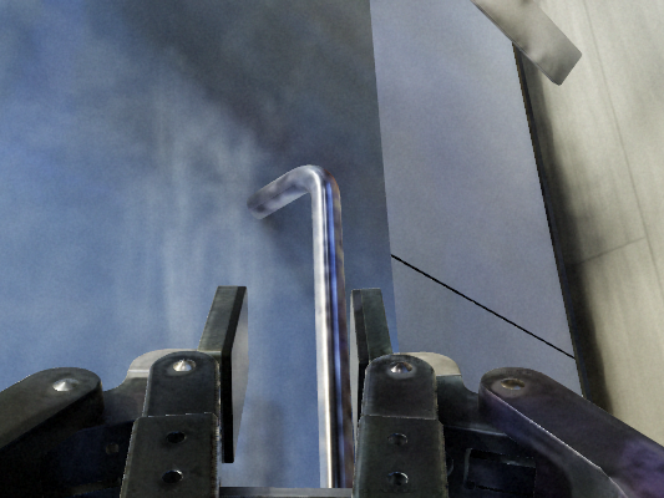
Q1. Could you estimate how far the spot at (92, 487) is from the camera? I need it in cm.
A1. 13.9 cm, roughly.

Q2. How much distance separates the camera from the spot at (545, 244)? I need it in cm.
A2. Around 93.7 cm.

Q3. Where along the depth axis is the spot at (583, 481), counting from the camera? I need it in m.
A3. It's roughly 0.119 m from the lens.

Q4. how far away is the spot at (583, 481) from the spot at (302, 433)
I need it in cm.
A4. Straight line: 12.1 cm.

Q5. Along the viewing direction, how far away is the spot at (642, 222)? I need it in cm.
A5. I'd say 95.4 cm.

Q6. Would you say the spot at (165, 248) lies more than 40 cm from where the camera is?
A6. no

